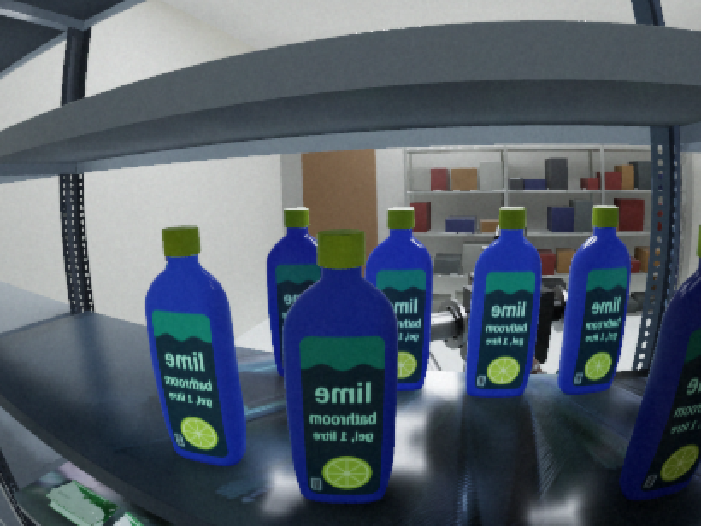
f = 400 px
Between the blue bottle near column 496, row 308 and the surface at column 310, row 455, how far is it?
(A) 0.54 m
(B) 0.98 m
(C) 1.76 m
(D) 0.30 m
D
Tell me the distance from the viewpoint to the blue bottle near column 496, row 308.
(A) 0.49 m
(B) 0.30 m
A
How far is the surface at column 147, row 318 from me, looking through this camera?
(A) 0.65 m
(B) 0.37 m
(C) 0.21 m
B
